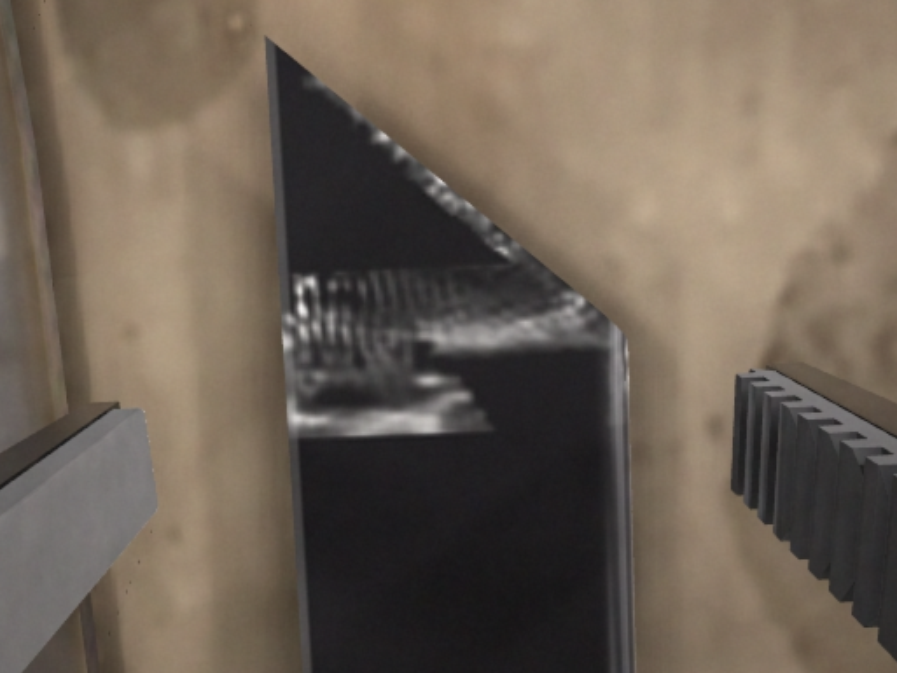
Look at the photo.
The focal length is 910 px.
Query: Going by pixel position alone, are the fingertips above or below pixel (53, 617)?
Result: Above
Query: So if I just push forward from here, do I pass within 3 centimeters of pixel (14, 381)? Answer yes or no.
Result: No
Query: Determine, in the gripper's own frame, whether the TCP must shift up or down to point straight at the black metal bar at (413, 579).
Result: Down
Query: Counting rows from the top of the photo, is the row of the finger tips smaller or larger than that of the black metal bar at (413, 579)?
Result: Smaller
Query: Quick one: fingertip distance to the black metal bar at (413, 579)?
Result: About 2.4 centimeters
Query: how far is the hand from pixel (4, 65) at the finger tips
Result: About 7.9 centimeters
